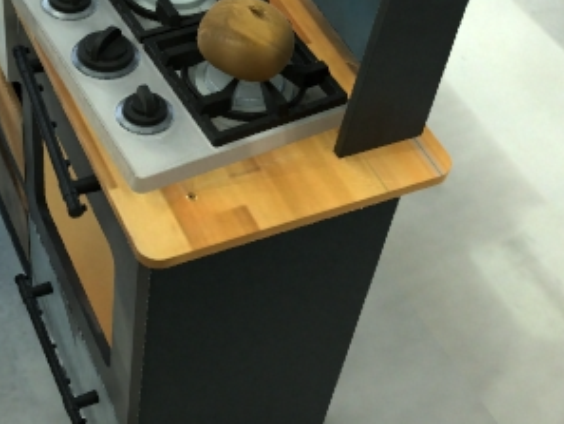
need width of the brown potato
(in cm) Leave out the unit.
8.3
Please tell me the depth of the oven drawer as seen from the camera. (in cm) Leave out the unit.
124.3
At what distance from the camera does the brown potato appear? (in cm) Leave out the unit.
88.0
